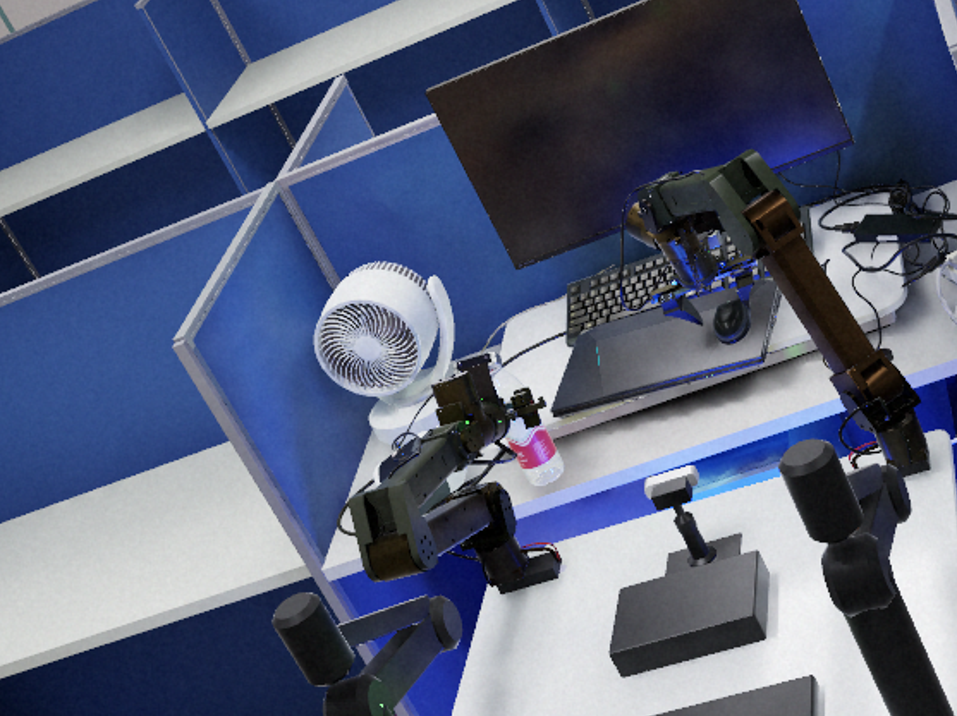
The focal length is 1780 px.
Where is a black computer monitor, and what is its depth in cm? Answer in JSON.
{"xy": [715, 93], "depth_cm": 288.0}
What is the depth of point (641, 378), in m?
2.77
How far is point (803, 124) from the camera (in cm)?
289.1
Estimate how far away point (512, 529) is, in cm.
254.7
